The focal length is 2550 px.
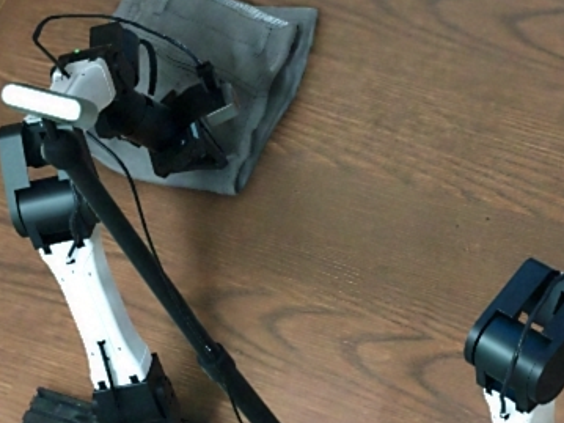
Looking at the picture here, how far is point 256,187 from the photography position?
125.91 inches

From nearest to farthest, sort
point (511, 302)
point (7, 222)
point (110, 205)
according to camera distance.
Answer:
1. point (110, 205)
2. point (511, 302)
3. point (7, 222)

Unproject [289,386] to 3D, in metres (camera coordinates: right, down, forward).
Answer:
(0.009, 0.208, 3.045)

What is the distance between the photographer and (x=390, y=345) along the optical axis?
3.025 metres

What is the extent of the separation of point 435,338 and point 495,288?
0.304 ft

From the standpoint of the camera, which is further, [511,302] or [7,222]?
[7,222]

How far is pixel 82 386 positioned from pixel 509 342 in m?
0.801

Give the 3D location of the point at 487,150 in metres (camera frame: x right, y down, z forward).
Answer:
(0.251, -0.075, 3.110)

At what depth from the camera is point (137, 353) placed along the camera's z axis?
291.1 cm

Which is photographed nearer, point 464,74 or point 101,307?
point 101,307

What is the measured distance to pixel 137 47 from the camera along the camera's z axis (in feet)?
10.258

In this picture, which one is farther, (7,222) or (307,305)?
(7,222)

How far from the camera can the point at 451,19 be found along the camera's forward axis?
3.221m

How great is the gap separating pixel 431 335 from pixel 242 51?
49.1 centimetres

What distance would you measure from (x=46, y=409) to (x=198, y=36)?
53.6 cm

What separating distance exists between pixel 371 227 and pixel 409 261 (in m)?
0.073

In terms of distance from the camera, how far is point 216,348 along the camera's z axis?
253.5 centimetres

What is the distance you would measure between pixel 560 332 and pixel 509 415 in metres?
0.115

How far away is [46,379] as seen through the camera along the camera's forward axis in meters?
3.167

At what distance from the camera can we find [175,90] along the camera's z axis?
3158 mm

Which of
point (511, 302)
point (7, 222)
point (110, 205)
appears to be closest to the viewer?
point (110, 205)

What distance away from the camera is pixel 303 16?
129.25 inches

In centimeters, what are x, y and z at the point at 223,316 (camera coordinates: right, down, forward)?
(-7.1, 12.9, 312.3)
